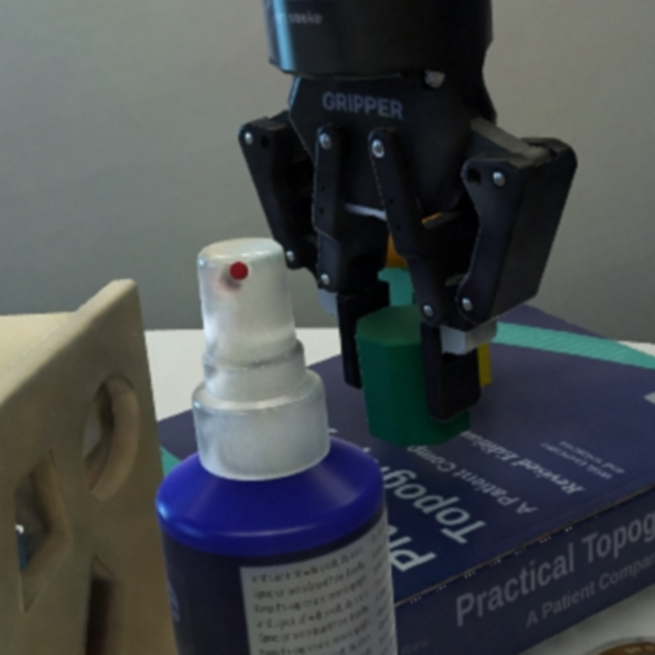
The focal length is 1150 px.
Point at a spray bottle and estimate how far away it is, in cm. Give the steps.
Pixel: (278, 568)
Endpoints: (174, 635), (394, 616)
Span in pixels = sqrt((394 - 174)^2 + (635 - 616)^2) = 221 px
Actual span ≈ 4.8 cm
Depth = focal length * actual span / span in pixels = 1150 * 4.8 / 221 = 25.0 cm
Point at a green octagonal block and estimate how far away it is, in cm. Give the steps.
Pixel: (409, 423)
Endpoints: (402, 304), (422, 445)
Span in pixels = sqrt((422 - 402)^2 + (445 - 304)^2) = 142 px
Actual span ≈ 5.4 cm
Depth = focal length * actual span / span in pixels = 1150 * 5.4 / 142 = 43.7 cm
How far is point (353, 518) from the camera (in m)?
0.23
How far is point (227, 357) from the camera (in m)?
0.23
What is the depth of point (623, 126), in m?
2.23
